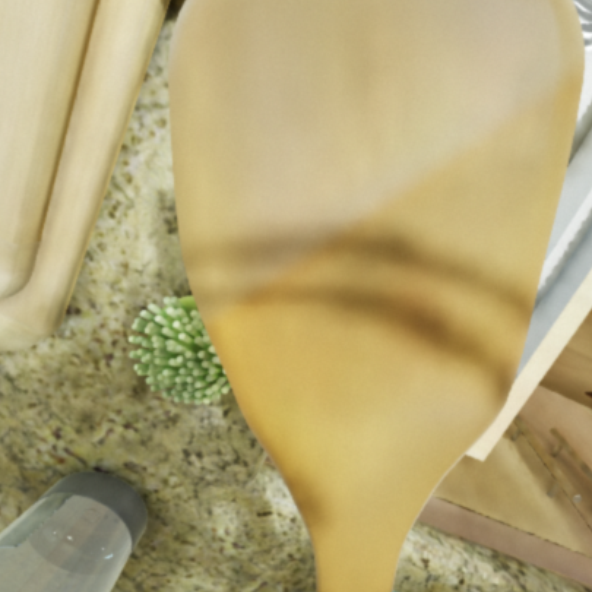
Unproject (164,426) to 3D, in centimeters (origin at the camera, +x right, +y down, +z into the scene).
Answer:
(-8.9, 9.3, 26.8)

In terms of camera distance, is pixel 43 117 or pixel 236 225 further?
pixel 43 117

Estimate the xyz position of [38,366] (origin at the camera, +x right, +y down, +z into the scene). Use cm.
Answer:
(-16.7, 4.9, 26.9)

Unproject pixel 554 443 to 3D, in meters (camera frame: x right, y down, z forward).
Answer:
(0.509, 0.290, 0.629)

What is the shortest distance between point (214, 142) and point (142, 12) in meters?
0.164

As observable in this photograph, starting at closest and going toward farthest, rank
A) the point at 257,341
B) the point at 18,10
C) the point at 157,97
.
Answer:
the point at 257,341 → the point at 18,10 → the point at 157,97

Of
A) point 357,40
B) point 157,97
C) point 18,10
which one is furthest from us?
point 157,97

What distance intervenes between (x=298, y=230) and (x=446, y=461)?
0.225 ft

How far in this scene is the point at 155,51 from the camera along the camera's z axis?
0.676ft

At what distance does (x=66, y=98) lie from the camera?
7.71 inches

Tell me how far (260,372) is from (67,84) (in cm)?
18.4

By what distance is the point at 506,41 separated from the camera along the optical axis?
0.058 m

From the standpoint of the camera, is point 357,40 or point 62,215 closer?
point 357,40

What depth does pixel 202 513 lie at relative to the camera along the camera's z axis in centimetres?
28.6

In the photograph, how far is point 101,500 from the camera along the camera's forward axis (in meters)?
0.263

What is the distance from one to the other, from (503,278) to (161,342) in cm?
18.0

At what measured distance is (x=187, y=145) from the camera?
7.1 centimetres

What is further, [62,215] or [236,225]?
[62,215]

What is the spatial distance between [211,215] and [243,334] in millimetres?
26

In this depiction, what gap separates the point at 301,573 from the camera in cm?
28.9

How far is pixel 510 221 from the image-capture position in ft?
0.224

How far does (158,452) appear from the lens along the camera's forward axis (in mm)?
275
